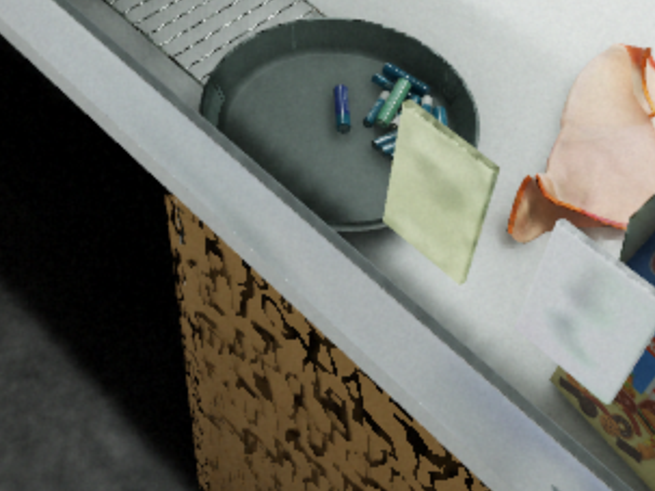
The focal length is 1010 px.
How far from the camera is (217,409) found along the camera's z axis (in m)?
1.265

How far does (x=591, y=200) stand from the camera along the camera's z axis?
2.987ft

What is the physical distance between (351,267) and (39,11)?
404 mm

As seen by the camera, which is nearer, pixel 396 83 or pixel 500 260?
pixel 500 260

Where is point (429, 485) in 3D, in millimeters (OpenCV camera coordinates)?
(87, 206, 877)

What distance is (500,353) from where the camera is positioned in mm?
826

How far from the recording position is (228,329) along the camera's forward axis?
103.7cm

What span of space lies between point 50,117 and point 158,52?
1.457ft

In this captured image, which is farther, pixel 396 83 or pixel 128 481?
pixel 128 481

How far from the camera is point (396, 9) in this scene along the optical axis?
3.458ft

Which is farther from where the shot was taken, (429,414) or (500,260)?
(500,260)

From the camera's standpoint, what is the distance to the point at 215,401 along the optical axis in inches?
49.22

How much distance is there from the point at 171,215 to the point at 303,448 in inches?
11.84

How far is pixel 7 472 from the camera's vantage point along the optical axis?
5.456 ft

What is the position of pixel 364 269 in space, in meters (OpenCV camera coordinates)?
(0.027, 0.017, 0.744)

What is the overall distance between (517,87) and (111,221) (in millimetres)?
683

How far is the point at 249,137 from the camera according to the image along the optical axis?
0.935 meters

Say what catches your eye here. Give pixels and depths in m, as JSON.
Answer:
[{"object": "peach folded sheet", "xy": [602, 109], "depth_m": 0.967}]
